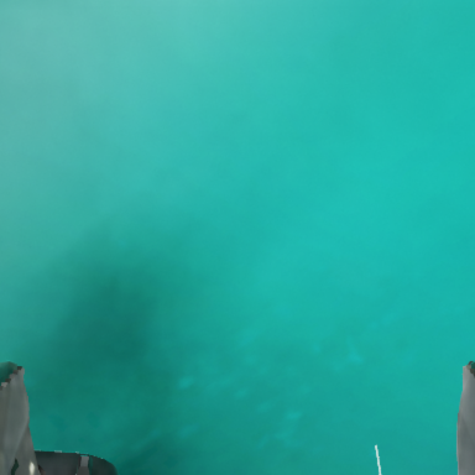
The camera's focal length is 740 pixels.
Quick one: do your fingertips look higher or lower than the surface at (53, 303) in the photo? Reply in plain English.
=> In the photo, the fingertips appear lower than the surface at (53, 303).
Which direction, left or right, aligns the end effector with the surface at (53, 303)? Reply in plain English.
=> To grasp the surface at (53, 303), the jaws have to slide left.
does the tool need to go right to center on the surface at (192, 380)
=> no
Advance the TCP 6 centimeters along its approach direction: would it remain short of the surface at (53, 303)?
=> yes
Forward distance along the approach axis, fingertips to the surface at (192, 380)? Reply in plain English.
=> Looking down the gripper's axis, the fingertips are behind the surface at (192, 380) by 12.8 centimeters.
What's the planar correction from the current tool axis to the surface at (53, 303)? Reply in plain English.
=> In the gripper's frame, pointing the fingers straight at the surface at (53, 303) calls for a shift of 5.7 centimeters to the left and 5.5 centimeters down.
